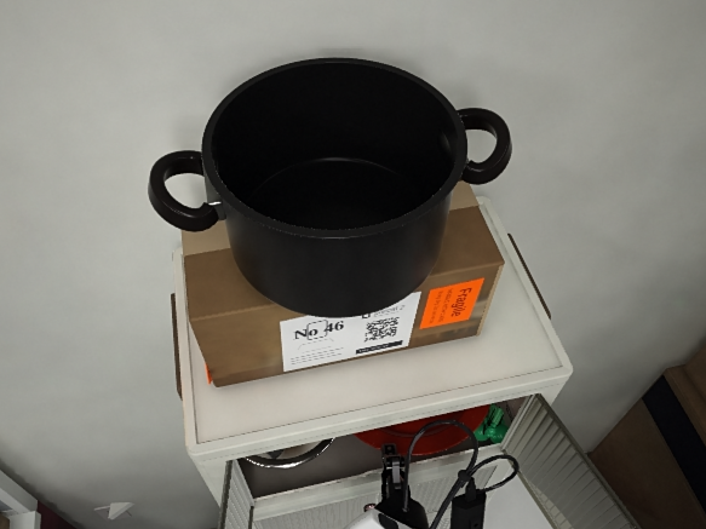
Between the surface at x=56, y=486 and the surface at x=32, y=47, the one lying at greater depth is the surface at x=56, y=486.
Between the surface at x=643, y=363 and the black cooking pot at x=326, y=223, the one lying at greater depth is the surface at x=643, y=363.
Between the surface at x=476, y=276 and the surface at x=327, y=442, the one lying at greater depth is the surface at x=327, y=442.
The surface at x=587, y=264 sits 46 inches from the camera.
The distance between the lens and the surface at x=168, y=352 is 44 inches.
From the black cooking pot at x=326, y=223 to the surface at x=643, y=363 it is 51 inches.
